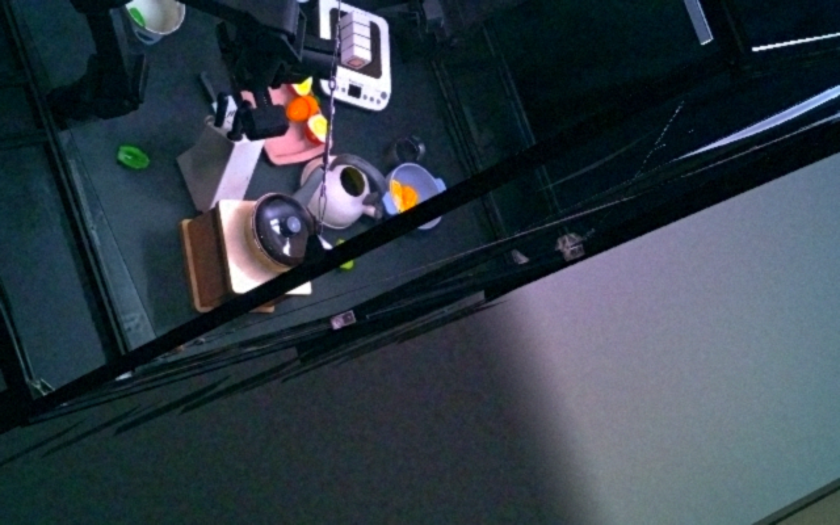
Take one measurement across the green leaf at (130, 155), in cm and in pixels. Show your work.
Real size ≈ 5.2 cm
Endpoints: (118, 150), (148, 164)
Size in pixels = √((148 − 118)² + (164 − 150)²) = 33 px
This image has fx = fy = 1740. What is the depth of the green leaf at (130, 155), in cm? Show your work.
Distance = focal length × real size ÷ size in pixels = 1740 × 5.2 ÷ 33 = 274.2 cm
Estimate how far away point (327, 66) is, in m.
2.433
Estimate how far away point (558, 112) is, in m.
3.259
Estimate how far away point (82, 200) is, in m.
2.603
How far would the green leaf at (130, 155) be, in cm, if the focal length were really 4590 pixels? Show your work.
Distance = focal length × real size ÷ size in pixels = 4590 × 5.2 ÷ 33 = 723.3 cm
